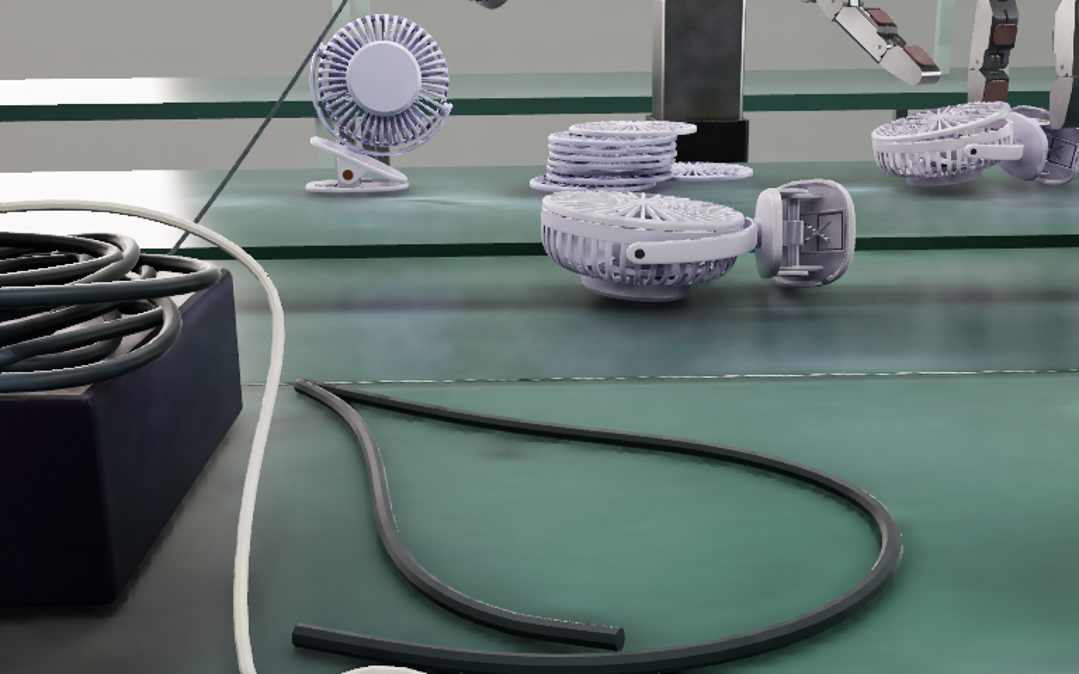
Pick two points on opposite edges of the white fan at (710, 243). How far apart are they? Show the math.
Real size ~ 20.1 cm
Endpoints: (553, 260), (855, 228)
Size in pixels = sqrt((855 - 553)**2 + (260 - 228)**2) = 304 px
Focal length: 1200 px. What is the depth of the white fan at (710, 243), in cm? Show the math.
Depth = focal length * real size / size in pixels = 1200 * 20.1 / 304 = 79.3 cm
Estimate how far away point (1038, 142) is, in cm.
122.9
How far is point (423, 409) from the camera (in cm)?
58.0
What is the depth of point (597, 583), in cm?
41.2
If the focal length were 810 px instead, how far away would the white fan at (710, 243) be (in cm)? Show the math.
Depth = focal length * real size / size in pixels = 810 * 20.1 / 304 = 53.6 cm
